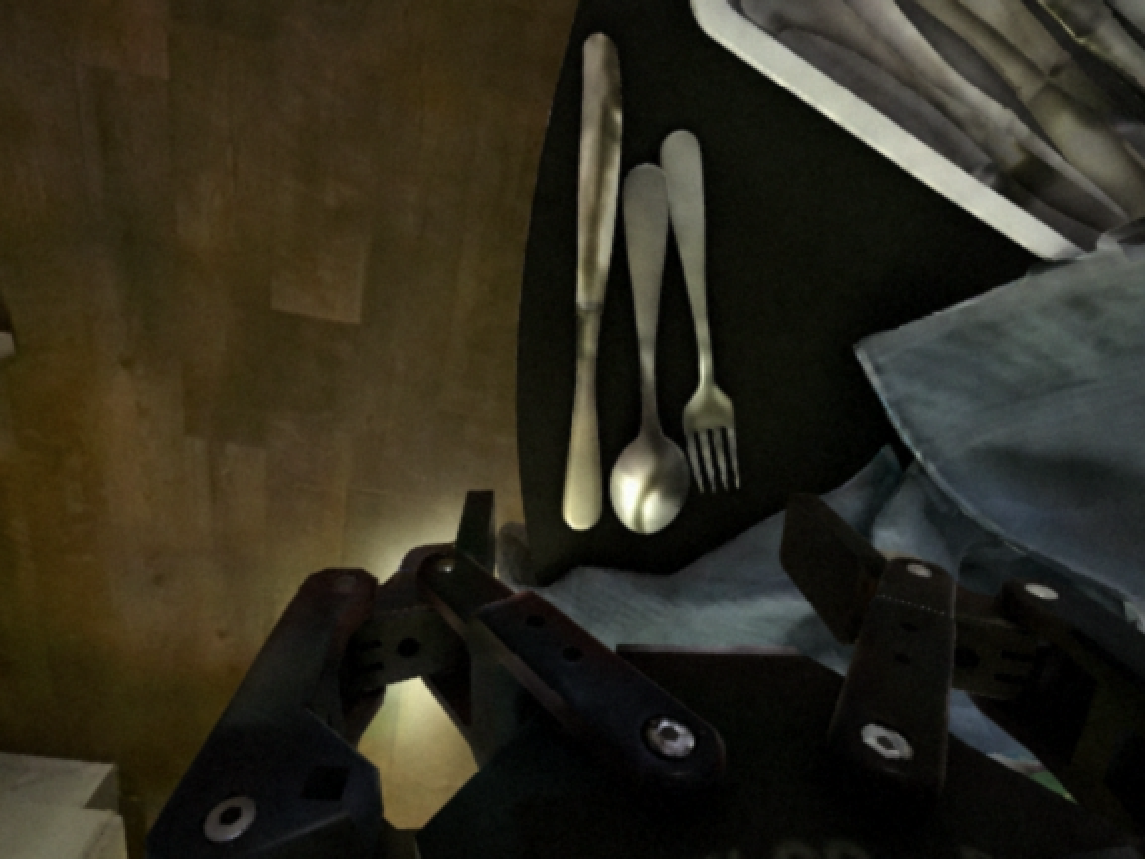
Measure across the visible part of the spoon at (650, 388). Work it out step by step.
Physical size ≈ 17.1 cm
Edges: (650, 165), (650, 532)
Apparent size = 532 − 165 = 367 px
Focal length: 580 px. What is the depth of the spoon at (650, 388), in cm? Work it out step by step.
Distance from the camera = focal length × physical size / apparent size = 580 × 17.1 / 367 = 27.0 cm
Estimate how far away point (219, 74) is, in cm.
85.7
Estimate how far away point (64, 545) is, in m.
1.152
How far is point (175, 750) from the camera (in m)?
1.365
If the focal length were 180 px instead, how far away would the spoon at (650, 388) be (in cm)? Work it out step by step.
Distance from the camera = focal length × physical size / apparent size = 180 × 17.1 / 367 = 8.4 cm
